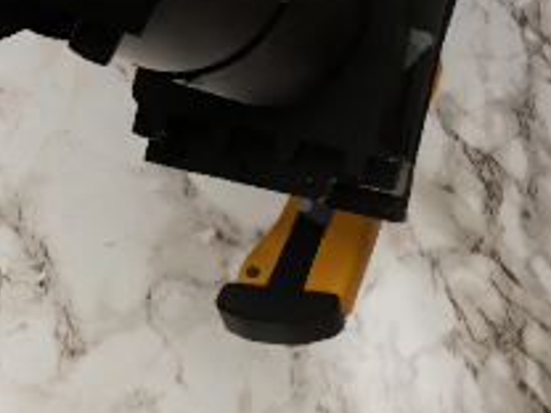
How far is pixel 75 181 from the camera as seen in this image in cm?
65.4

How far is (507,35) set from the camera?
688 millimetres

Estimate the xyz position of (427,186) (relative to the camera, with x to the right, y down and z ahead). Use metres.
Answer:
(0.069, -0.009, 0.634)

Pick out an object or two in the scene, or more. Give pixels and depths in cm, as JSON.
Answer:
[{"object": "yellow utility knife", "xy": [313, 268], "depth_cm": 43.3}]

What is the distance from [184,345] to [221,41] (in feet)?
0.999

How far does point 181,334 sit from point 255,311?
0.568ft

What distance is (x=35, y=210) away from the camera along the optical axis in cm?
64.5

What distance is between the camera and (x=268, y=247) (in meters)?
0.441

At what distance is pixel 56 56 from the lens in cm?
70.7

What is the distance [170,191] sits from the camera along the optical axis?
645mm

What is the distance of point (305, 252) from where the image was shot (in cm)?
43.6

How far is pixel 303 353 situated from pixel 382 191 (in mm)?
217

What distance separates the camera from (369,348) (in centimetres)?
58.4

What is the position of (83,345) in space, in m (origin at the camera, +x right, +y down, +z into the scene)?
(-0.083, 0.060, 0.596)
